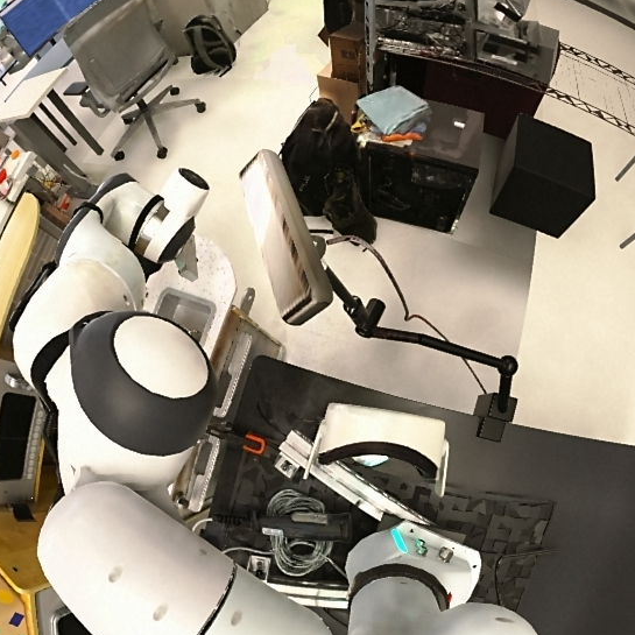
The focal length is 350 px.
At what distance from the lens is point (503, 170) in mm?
1248

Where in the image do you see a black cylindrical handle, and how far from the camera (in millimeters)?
(343, 533), 479 millimeters

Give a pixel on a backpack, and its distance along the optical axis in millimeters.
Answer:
(338,183), 1212 millimeters

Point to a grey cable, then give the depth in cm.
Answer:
[314, 557], 50.1 cm

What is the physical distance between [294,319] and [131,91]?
1901mm

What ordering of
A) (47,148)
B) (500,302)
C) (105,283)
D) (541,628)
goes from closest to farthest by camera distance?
(105,283)
(541,628)
(500,302)
(47,148)

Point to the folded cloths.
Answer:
[389,125]

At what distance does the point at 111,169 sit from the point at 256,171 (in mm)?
2205

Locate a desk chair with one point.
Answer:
(117,60)

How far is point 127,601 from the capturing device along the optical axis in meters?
0.117

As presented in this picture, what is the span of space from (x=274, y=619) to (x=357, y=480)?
15.44 inches

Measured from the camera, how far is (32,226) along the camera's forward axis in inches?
19.14

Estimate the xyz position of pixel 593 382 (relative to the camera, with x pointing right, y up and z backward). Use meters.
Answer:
(1.169, -0.290, -1.137)

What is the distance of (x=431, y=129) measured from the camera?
106.2 cm

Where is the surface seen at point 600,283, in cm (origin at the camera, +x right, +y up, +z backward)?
(131.5, 15.8, -124.0)

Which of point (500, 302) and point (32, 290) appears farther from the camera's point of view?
point (500, 302)

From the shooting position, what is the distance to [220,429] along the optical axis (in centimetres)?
58.4

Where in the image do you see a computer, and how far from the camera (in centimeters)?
(441, 191), 124.0 centimeters

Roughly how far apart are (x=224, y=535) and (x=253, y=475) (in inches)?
5.54

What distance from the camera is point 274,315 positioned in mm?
1427

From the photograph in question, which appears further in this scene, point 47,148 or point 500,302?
point 47,148

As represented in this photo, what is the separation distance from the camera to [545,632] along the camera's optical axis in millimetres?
399

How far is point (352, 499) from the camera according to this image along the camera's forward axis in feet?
1.677
